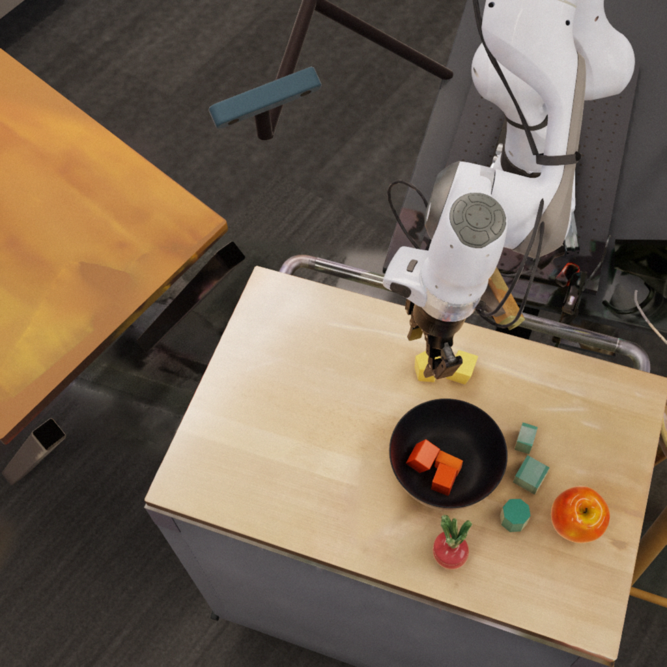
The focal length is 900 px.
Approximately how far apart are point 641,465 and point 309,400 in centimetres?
51.4

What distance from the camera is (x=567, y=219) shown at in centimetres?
115.1

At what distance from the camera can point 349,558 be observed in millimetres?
1303

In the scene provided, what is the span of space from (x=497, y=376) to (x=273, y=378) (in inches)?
14.11

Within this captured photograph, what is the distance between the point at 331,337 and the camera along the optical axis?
1490 mm

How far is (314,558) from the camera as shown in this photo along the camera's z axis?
130.5cm

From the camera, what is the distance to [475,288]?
1.15 meters

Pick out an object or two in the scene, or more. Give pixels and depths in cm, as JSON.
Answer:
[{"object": "red radish", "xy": [448, 543], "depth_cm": 118.8}, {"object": "green block", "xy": [512, 518], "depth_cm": 128.5}, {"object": "orange red apple", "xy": [581, 525], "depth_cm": 123.4}, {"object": "orange block", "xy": [425, 451], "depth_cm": 133.5}]

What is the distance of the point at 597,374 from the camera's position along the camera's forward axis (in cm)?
143.6

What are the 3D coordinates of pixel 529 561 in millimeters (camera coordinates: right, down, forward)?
(280, 325, 1291)

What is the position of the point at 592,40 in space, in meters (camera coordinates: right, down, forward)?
(0.390, -0.441, 1.361)

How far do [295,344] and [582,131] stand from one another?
2.654ft

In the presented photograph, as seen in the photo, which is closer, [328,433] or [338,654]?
[328,433]

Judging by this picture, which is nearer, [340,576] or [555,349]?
[340,576]

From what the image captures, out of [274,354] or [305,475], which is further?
[274,354]

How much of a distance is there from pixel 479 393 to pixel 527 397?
7.5 centimetres

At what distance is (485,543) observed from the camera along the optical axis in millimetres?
1306

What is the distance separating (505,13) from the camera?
3.556 ft
